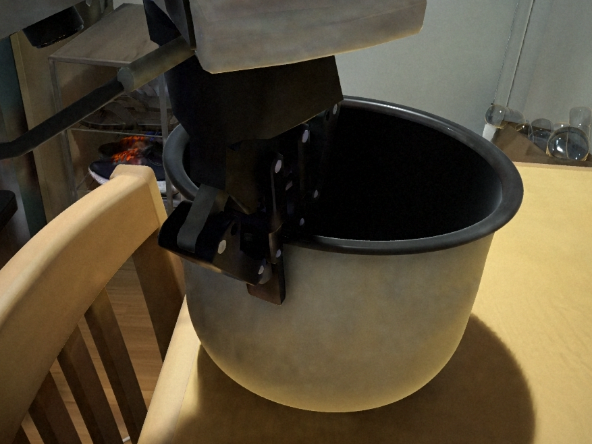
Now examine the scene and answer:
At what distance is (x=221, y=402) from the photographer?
440 millimetres

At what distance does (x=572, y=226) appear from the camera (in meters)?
0.68

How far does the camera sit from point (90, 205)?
1.530 ft

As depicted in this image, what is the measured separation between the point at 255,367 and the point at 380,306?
0.09 metres

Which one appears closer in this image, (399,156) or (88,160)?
(399,156)

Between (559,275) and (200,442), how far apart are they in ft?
1.31

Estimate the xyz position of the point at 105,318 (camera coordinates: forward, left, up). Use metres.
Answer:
(0.485, 0.155, -0.079)

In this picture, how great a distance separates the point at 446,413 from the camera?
1.446ft

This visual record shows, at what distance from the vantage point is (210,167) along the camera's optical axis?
239 mm

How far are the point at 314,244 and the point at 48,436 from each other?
0.25 m

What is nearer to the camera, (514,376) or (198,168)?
(198,168)

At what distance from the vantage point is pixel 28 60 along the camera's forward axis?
148.3cm

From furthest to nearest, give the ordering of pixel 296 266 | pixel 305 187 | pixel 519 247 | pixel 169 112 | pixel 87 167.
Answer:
pixel 87 167, pixel 169 112, pixel 519 247, pixel 296 266, pixel 305 187

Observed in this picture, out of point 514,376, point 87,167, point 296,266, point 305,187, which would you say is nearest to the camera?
point 305,187

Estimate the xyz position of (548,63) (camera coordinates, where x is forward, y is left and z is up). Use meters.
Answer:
(1.977, -0.871, 0.546)

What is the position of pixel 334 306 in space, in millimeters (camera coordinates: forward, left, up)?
(329, -22, -47)

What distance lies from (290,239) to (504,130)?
1.63m

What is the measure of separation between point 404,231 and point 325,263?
22.5 centimetres

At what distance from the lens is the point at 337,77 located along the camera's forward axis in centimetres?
23.6

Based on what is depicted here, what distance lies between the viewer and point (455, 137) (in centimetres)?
45.2

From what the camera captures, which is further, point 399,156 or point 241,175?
point 399,156

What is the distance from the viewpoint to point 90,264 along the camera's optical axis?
0.46m

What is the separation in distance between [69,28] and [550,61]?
6.665 feet
